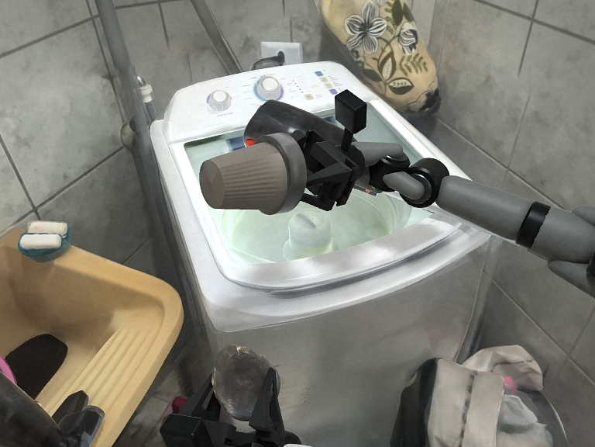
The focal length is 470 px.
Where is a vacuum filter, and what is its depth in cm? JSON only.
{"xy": [233, 185], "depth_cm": 52.8}
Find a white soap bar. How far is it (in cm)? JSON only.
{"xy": [33, 238], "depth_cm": 89.2}
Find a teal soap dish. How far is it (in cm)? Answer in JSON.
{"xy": [32, 254], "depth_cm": 90.1}
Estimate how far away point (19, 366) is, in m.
0.957
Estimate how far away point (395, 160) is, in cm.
68.2
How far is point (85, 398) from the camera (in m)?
0.721
